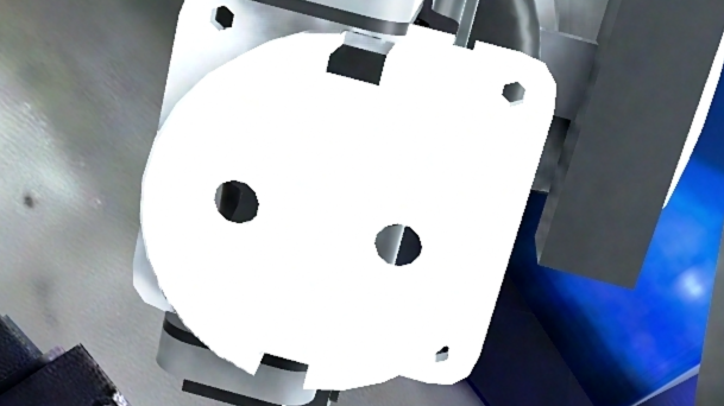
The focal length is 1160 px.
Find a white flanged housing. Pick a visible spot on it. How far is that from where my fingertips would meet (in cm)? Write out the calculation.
Where the fingertips would meet: pixel (248, 323), depth ≈ 7.8 cm
White flanged housing: pixel (247, 279), depth ≈ 13.5 cm
Ahead = object depth - fingertip depth = 13.5 - 7.8 = 5.7 cm
Right of the fingertips ≈ -0.5 cm
Down from the fingertips ≈ -0.2 cm
Distance = sqrt(ahead^2 + right^2 + down^2) = sqrt(5.7^2 + (-0.5)^2 + (-0.2)^2) = 5.7 cm
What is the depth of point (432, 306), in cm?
13.3
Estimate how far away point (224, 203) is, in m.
0.210
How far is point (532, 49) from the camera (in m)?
0.256
